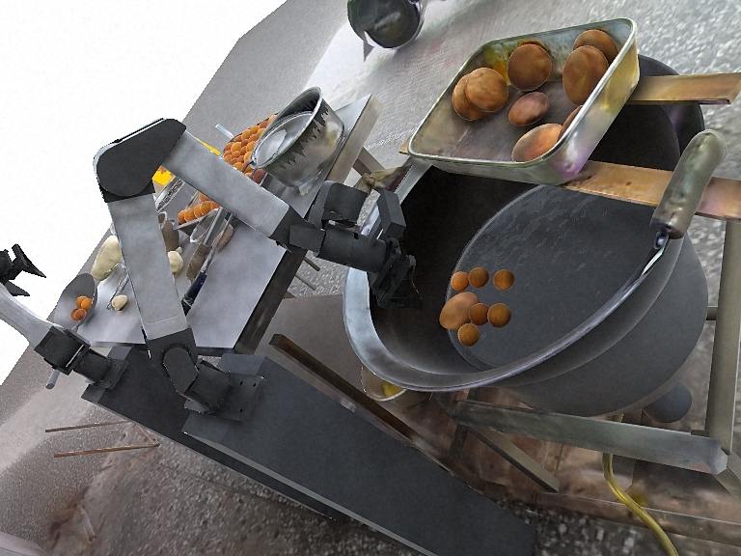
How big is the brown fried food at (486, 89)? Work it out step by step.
Actual span ≈ 7.7 cm
Edges: (470, 73), (502, 106)
Apparent span = √((502 - 470)² + (106 - 73)²) = 46 px
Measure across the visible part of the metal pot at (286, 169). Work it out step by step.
Actual span ≈ 17.7 cm
Edges: (268, 173), (332, 109)
Apparent span = √((332 - 268)² + (173 - 109)²) = 91 px
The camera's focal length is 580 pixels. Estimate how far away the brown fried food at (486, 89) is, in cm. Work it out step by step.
Depth = focal length · actual span / apparent span = 580 · 7.7 / 46 = 97.1 cm
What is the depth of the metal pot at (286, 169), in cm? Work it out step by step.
Depth = focal length · actual span / apparent span = 580 · 17.7 / 91 = 112.8 cm
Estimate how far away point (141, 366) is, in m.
1.35
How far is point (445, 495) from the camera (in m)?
1.10
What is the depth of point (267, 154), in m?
1.10
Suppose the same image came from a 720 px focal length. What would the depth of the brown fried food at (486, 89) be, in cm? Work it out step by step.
Depth = focal length · actual span / apparent span = 720 · 7.7 / 46 = 120.5 cm
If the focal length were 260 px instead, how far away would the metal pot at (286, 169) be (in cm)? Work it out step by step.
Depth = focal length · actual span / apparent span = 260 · 17.7 / 91 = 50.6 cm
